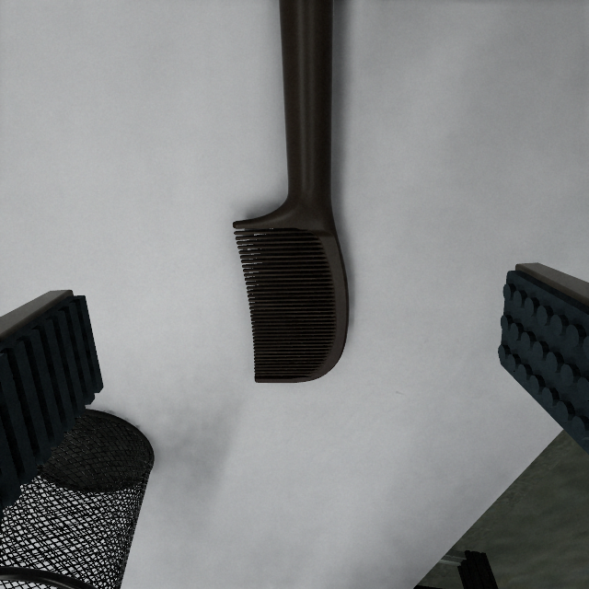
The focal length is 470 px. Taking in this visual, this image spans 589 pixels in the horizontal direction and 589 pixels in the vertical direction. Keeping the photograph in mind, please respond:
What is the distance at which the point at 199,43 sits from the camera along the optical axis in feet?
0.577

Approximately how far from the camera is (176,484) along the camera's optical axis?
0.330 metres

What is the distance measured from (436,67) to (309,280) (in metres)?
0.105

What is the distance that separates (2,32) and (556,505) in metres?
1.795

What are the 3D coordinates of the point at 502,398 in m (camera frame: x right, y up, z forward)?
(0.128, -0.065, 0.288)

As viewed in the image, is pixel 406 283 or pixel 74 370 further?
pixel 406 283

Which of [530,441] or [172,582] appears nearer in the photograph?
[530,441]

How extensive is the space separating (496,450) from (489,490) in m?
0.045

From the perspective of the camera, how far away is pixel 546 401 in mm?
72

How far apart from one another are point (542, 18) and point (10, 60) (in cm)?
20.1

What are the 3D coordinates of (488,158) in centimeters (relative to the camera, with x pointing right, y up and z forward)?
(8.4, 5.9, 20.3)

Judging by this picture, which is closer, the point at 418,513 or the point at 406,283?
the point at 406,283

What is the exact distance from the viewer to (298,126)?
17.5 centimetres

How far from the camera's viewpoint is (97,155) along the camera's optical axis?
199mm

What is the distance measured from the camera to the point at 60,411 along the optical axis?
0.248 feet

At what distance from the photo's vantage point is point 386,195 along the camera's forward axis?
0.695 ft

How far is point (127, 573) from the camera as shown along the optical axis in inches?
15.71
